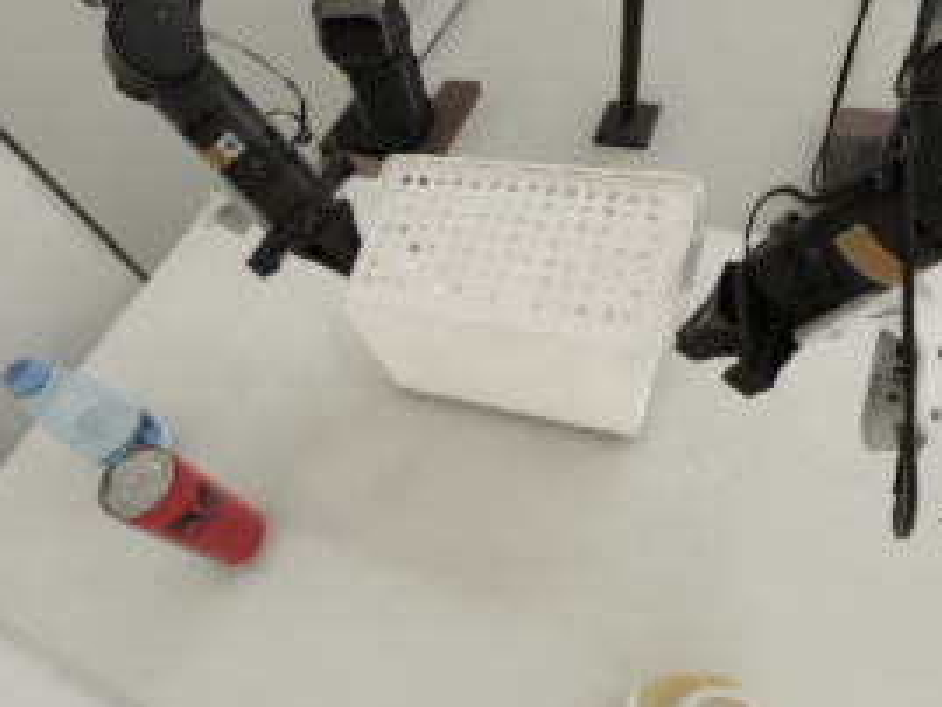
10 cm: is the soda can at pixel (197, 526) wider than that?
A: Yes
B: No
B
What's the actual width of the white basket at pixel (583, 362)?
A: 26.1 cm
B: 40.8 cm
A
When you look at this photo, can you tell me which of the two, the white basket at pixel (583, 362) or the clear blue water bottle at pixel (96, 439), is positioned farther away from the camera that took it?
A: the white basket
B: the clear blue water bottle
B
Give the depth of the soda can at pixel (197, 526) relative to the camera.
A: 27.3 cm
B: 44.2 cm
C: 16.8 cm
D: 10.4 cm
B
